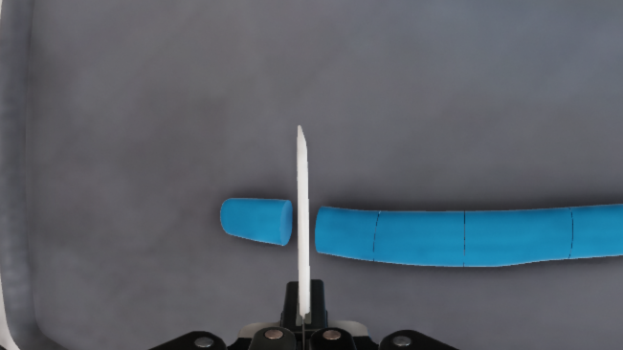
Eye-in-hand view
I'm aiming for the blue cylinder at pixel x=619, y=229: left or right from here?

right

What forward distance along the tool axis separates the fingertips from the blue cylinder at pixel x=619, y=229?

43 millimeters

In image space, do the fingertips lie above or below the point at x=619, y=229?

below

